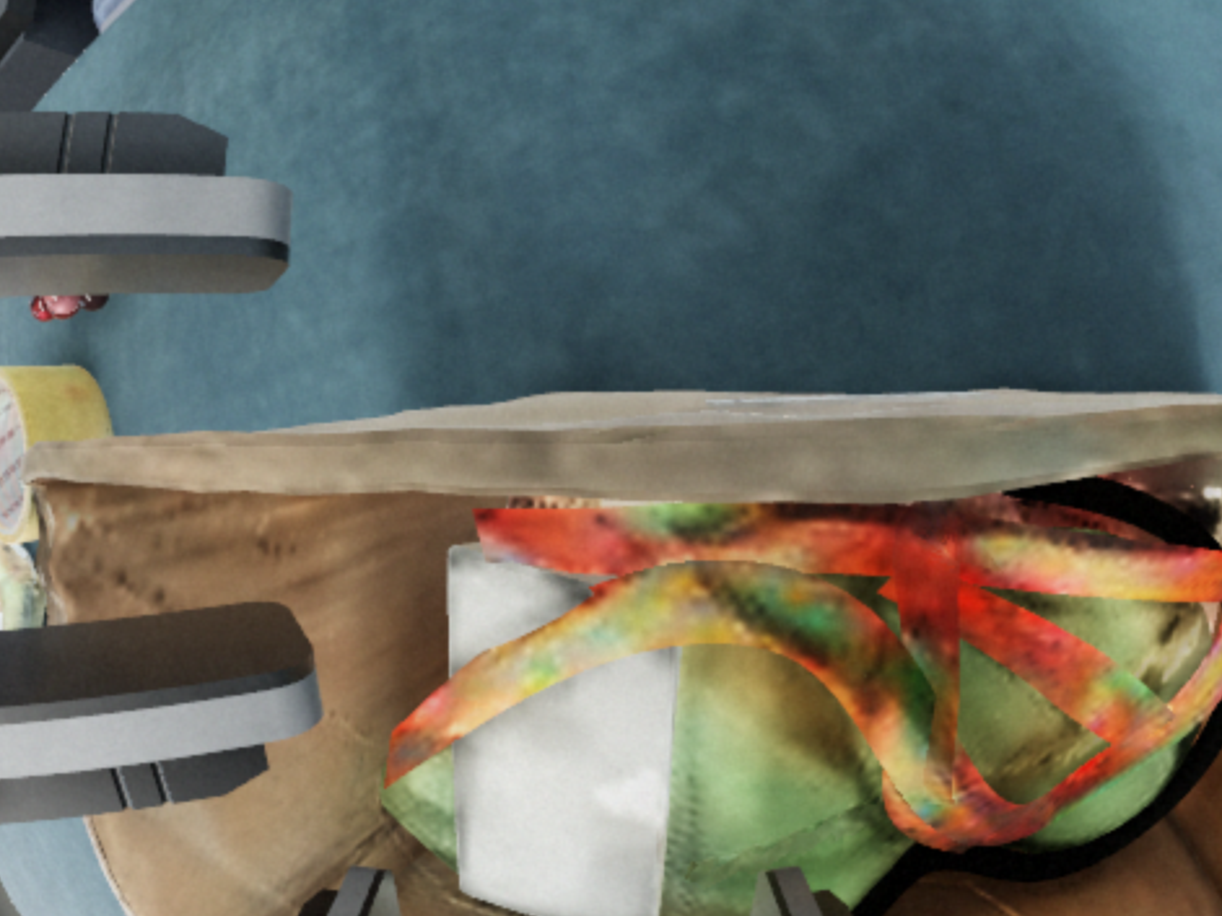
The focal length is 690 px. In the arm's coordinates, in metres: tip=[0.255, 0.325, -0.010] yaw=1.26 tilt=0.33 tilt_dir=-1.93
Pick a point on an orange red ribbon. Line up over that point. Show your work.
Orange red ribbon: pixel (714, 566)
Where the gripper would land: (613, 840)
Offset right in the image ≈ 0.017 m
Offset up in the image ≈ 0.062 m
Image right, in the arm's axes = (cos(yaw), sin(yaw)) = (cos(1.26), sin(1.26)) = (0.306, 0.952)
Image up, in the arm's axes = (-sin(yaw), cos(yaw)) = (-0.952, 0.306)
Move = offset right × image right + offset up × image up = 0.017 × (0.306, 0.952) + 0.062 × (-0.952, 0.306) = (-0.054, 0.035) m
New position = tip + move = (0.255, 0.325) + (-0.054, 0.035) = (0.201, 0.360) m
Length of the move = √((-0.054)² + 0.035²) = 0.064 m
Lined up to begin with (within 0.02 m)? 0.064 ≥ 0.02, so no
